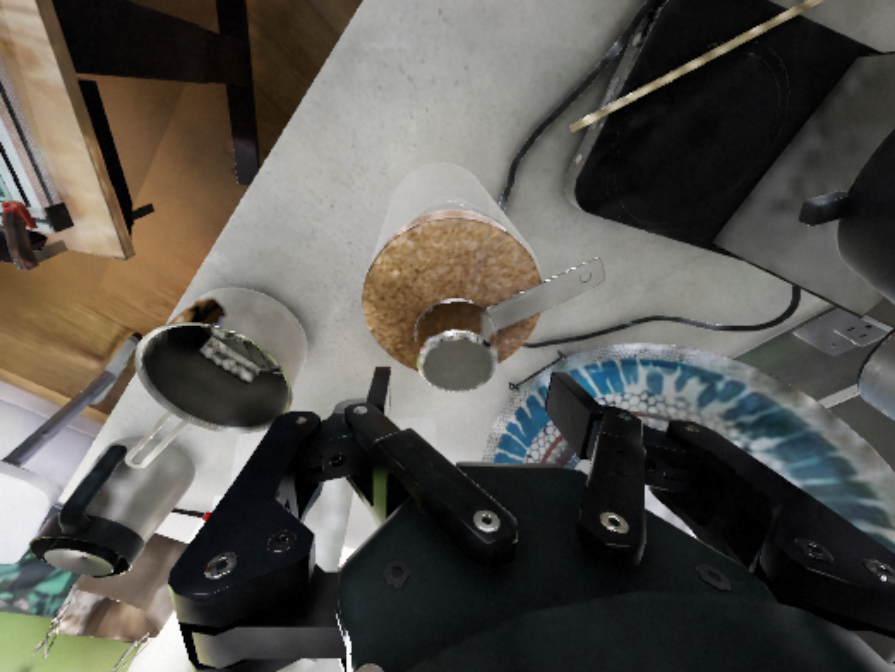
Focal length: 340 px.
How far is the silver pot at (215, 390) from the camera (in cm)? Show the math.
Actual size ≈ 17.0 cm
Edges: (187, 306), (226, 433)
Size in the image = √((226 − 187)² + (433 − 306)²) = 133 px
Depth = focal length × actual size / size in the image = 340 × 17.0 / 133 = 43.5 cm
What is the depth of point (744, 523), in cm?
9.2
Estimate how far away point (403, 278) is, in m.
0.20
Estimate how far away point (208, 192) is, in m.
1.22
